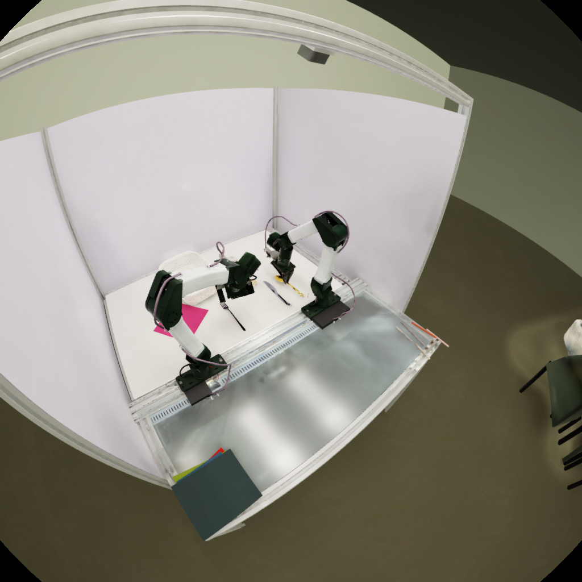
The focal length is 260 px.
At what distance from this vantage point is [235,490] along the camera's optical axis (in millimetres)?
607

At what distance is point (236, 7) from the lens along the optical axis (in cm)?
16.0

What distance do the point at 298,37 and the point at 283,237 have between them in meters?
0.881

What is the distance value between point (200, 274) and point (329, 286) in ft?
2.074

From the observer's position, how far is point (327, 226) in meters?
0.908

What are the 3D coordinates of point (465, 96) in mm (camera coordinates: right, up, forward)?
(549, 613, 541)

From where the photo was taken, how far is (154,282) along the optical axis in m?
0.630

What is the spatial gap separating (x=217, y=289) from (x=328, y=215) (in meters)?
0.495

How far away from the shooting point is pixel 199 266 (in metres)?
1.369

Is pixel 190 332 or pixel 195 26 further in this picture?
pixel 190 332

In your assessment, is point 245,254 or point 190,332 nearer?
point 190,332

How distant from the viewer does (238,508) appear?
565 millimetres

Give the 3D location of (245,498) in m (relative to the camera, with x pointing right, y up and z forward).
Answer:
(-0.131, -0.600, 0.591)

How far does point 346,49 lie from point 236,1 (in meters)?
0.187

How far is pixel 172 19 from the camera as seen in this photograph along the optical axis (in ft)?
0.453

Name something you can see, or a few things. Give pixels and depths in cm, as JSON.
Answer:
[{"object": "dark square sheet", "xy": [214, 492], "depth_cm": 59.6}]

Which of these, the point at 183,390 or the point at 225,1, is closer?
the point at 225,1

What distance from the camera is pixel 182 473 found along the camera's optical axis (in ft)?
2.075
